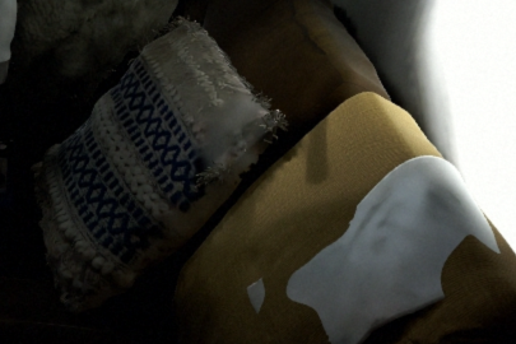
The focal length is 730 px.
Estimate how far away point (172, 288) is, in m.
1.282
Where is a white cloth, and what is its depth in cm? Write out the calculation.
Position in the image: (381, 243)
Edges: (318, 313), (469, 192)
Apparent span = √((469 − 318)² + (313 − 192)²) = 193 px
Physical span ≈ 25.1 cm
Distance = focal length × physical span / apparent span = 730 × 25.1 / 193 = 94.9 cm
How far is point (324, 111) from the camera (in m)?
1.216
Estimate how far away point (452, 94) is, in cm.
129.5
